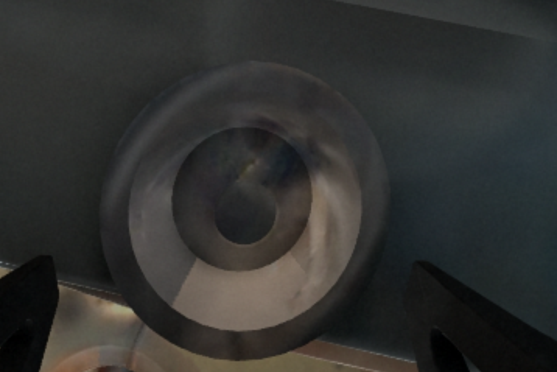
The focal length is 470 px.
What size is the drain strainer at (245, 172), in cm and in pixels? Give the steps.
Actual span ≈ 6.6 cm
Edges: (245, 62), (245, 361)
Span in the image = 361 − 62 = 299 px
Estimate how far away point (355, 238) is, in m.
0.104
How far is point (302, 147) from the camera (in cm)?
12.4
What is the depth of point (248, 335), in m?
0.104
